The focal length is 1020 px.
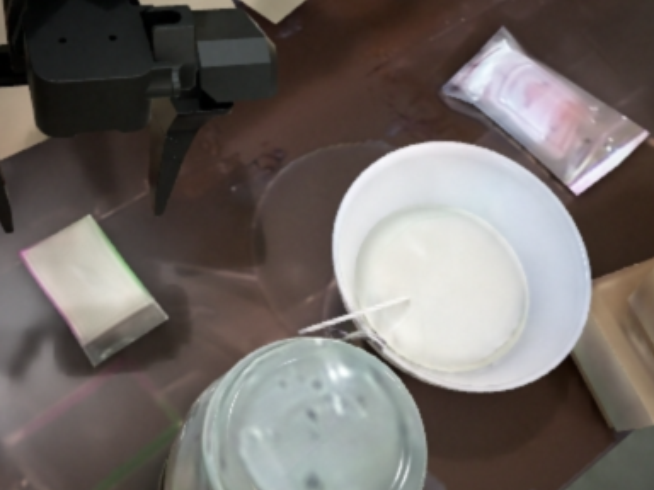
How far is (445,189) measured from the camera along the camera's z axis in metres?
0.595

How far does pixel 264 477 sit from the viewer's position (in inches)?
15.20

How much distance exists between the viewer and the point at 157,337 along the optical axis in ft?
1.784

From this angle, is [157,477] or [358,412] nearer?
[358,412]

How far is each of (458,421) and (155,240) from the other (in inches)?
7.73

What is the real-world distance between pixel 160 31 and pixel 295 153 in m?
0.209

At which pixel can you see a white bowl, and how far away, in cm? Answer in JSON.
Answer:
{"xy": [520, 216], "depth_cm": 59.3}

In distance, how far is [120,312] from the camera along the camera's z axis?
540 mm

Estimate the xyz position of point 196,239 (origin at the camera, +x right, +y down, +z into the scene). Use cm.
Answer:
(-7.3, -0.3, 57.4)

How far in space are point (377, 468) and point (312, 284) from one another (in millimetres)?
195

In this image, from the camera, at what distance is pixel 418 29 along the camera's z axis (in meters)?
0.678

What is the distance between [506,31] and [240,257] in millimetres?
256

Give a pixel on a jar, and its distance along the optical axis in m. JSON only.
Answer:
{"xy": [261, 441], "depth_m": 0.392}

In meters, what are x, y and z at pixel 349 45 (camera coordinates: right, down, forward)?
(0.015, -0.128, 0.659)

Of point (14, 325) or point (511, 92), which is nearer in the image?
point (14, 325)

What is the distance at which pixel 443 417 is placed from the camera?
565mm

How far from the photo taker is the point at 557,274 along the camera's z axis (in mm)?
578

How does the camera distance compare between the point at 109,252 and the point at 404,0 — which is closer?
the point at 109,252

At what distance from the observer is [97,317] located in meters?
0.535
